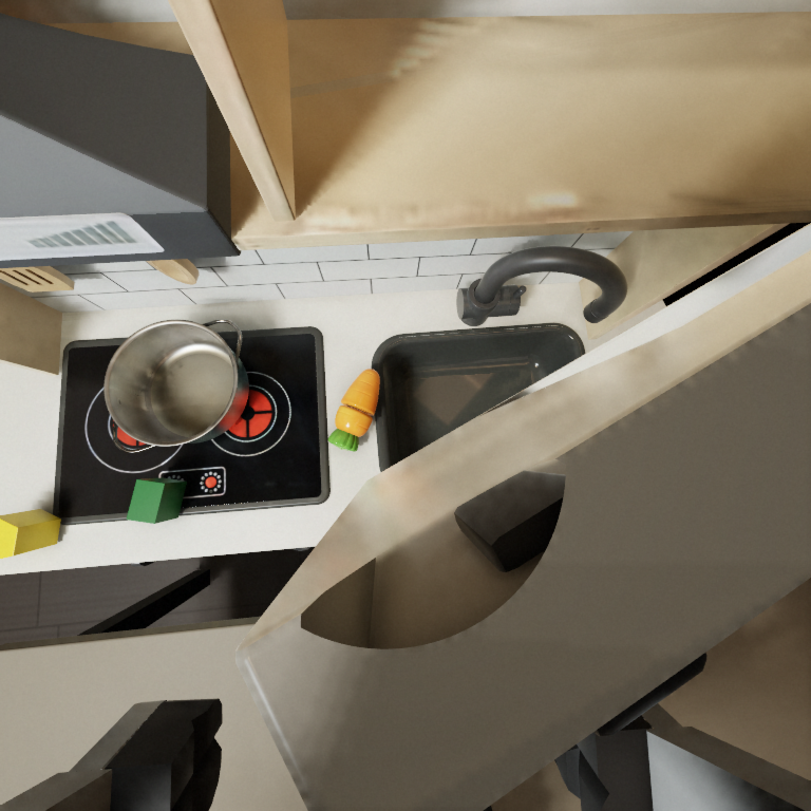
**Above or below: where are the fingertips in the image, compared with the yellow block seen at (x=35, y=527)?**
Below.

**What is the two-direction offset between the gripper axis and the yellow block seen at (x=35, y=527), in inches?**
12.8 inches left and 0.9 inches down.

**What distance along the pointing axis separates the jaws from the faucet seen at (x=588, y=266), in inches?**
7.4 inches.

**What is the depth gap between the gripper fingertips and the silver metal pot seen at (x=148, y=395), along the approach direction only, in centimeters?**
31.9 centimeters.

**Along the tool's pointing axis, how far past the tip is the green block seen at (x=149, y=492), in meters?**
0.279 meters.

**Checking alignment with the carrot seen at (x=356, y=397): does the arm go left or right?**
Left.

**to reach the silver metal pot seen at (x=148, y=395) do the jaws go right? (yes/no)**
No.

